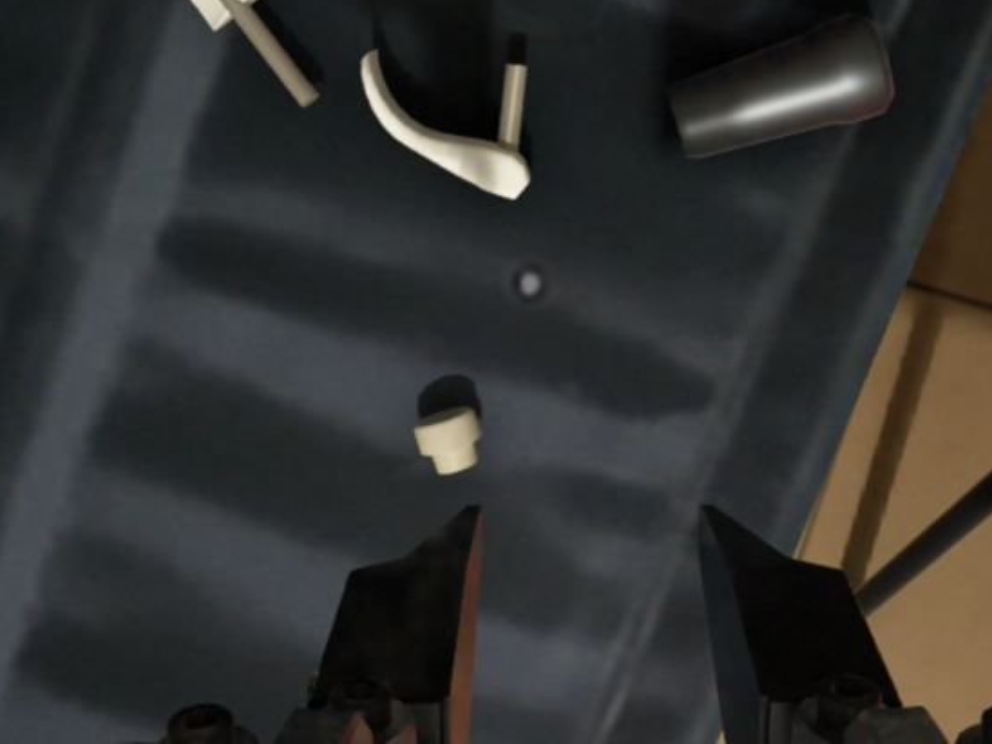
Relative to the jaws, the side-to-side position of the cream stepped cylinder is 2 cm to the left.
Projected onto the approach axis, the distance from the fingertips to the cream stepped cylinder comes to 7 cm.
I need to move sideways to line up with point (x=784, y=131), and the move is 4 cm to the right.
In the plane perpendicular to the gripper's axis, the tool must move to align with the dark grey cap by 3 cm to the right and 5 cm up.
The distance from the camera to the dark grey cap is 24 cm.
